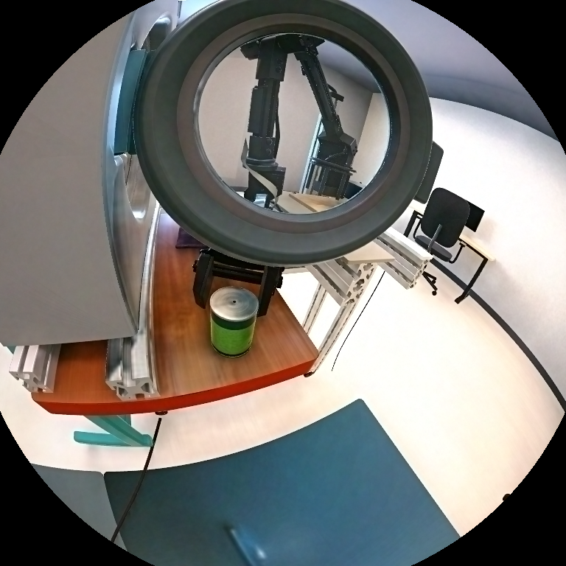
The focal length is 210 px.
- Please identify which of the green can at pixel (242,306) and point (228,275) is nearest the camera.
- the green can at pixel (242,306)
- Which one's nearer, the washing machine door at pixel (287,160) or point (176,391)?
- the washing machine door at pixel (287,160)
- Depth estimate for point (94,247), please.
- 92 millimeters
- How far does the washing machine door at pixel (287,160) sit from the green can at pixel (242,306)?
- 122 millimeters
